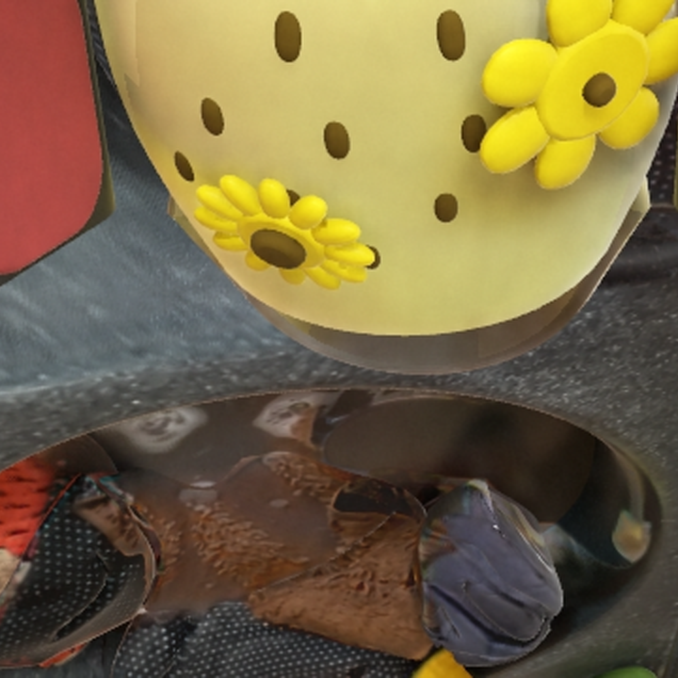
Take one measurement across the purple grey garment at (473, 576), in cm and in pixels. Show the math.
Physical size ~ 9.8 cm
Edge pixels: (422, 595), (547, 550)
Size in pixels = sqrt((547 - 422)**2 + (595 - 550)**2) = 133 px
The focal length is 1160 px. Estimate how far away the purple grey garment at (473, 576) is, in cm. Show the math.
Distance from the camera = focal length * physical size / size in pixels = 1160 * 9.8 / 133 = 85.5 cm
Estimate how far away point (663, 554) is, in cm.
79.4
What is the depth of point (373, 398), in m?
0.72
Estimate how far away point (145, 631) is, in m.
0.89
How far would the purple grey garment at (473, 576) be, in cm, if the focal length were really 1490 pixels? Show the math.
Distance from the camera = focal length * physical size / size in pixels = 1490 * 9.8 / 133 = 109.8 cm
